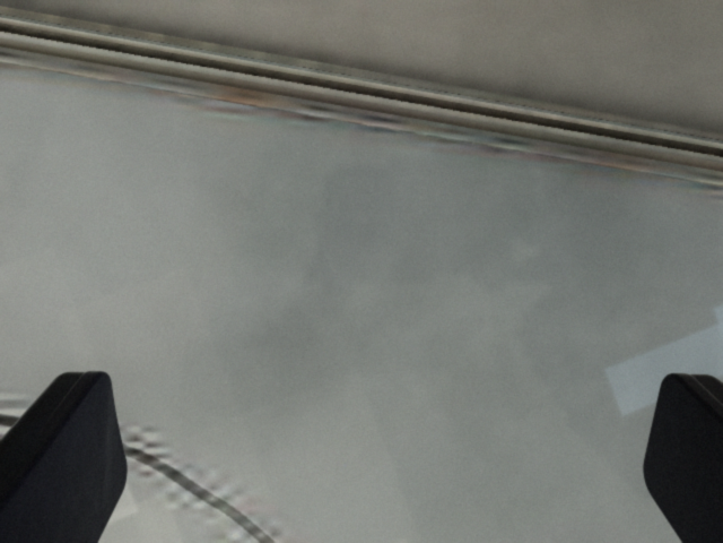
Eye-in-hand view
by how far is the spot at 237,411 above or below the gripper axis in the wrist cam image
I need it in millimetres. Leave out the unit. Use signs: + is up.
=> -35
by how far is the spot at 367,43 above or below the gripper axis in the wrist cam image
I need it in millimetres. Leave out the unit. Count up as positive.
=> 57
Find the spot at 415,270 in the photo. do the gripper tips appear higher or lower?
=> lower
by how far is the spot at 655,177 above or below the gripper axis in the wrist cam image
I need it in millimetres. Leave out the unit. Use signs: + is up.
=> 23
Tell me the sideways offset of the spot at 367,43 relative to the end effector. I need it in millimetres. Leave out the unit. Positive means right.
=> -3
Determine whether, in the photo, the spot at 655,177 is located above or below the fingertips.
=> above
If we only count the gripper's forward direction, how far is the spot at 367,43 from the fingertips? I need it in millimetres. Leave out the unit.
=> 89
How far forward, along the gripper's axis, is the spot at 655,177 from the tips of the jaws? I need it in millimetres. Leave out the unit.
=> 66
